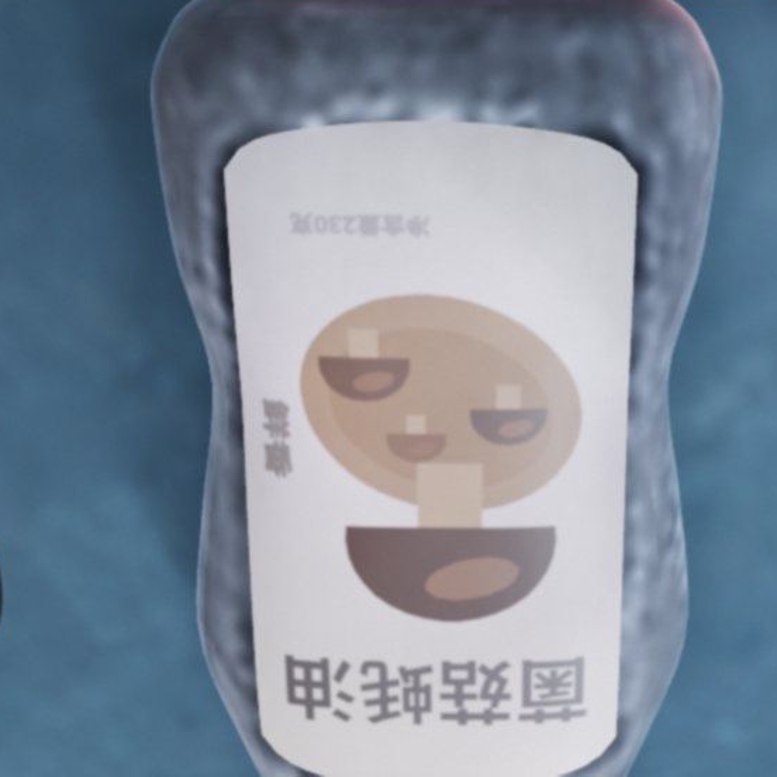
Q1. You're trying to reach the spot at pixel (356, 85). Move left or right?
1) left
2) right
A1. 1

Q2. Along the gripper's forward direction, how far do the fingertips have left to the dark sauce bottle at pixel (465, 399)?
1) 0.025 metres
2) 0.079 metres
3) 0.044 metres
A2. 1

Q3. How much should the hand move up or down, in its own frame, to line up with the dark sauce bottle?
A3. Up by 0.002 metres

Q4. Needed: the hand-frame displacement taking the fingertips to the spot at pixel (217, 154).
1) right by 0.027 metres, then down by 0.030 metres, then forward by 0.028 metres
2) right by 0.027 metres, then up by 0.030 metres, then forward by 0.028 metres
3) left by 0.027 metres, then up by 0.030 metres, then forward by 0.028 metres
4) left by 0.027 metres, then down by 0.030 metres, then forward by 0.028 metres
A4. 3

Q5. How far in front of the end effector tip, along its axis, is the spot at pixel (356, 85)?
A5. 0.025 metres

